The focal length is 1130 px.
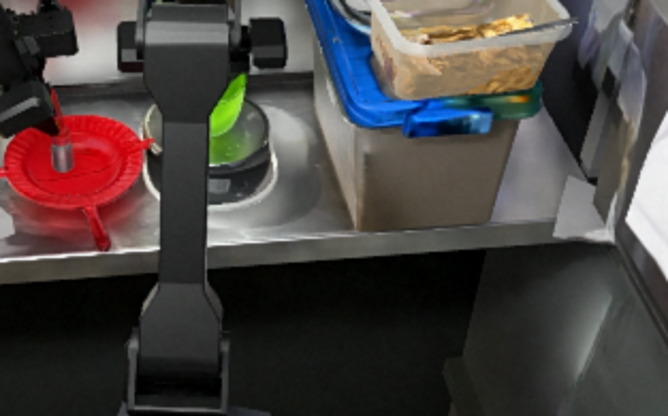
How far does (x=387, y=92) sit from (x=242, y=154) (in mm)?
224

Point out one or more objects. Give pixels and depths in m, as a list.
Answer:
- blue storage box lid (340, 41): 1.235 m
- red dough press (26, 161): 1.284 m

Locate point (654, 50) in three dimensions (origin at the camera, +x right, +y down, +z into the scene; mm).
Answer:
(312, -155, 1146)

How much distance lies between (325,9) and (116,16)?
0.866 ft

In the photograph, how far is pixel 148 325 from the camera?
93.2cm

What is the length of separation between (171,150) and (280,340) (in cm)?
100.5

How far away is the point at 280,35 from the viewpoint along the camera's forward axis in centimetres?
124.3

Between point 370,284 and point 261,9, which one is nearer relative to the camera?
point 261,9

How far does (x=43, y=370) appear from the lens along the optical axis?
1.813 m

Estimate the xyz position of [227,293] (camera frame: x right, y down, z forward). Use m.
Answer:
(-0.168, 0.134, 1.779)

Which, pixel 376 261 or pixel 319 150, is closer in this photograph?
pixel 319 150

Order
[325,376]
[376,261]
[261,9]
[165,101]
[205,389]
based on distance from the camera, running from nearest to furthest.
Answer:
[165,101] < [205,389] < [261,9] < [376,261] < [325,376]

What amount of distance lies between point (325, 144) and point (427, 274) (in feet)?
1.650

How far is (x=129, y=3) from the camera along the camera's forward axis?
4.393ft

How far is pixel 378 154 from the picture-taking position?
1.193 m

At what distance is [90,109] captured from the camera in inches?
55.72

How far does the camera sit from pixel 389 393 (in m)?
2.023

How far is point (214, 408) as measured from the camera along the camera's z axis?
3.107 ft
